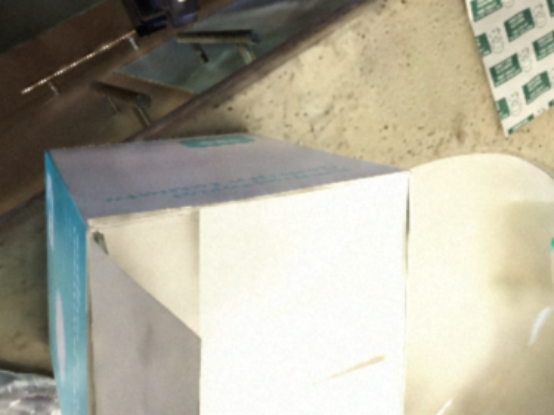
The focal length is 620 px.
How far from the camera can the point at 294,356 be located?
0.20 m

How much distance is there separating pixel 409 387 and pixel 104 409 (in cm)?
50.1

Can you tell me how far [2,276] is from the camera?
0.32 m

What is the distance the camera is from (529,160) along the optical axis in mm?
442

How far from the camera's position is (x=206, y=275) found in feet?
0.61

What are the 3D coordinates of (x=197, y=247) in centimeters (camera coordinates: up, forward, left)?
(-1.1, 18.7, 2.2)

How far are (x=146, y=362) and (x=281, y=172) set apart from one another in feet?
0.33

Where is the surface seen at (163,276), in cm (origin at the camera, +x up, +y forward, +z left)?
(-1.9, 18.4, 3.1)

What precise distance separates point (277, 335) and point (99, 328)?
53 millimetres

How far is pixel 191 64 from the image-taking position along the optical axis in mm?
614

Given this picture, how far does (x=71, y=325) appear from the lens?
22.4 cm

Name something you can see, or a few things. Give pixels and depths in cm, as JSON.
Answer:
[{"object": "white box", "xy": [284, 343], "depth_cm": 20.2}]

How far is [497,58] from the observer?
399 mm

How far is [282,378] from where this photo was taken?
8.06 inches
